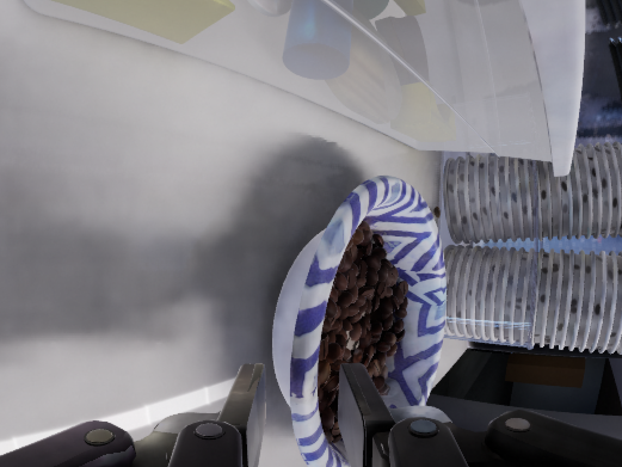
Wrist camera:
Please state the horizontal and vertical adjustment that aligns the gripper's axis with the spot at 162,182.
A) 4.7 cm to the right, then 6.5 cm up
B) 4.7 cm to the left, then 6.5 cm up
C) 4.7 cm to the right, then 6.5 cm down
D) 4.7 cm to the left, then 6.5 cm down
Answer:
B)
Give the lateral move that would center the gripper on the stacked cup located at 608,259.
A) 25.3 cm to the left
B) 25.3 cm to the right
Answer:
B)
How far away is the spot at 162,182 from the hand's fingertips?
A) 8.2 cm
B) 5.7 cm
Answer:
A)
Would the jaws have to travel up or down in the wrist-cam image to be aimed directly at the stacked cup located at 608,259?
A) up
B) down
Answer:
A)
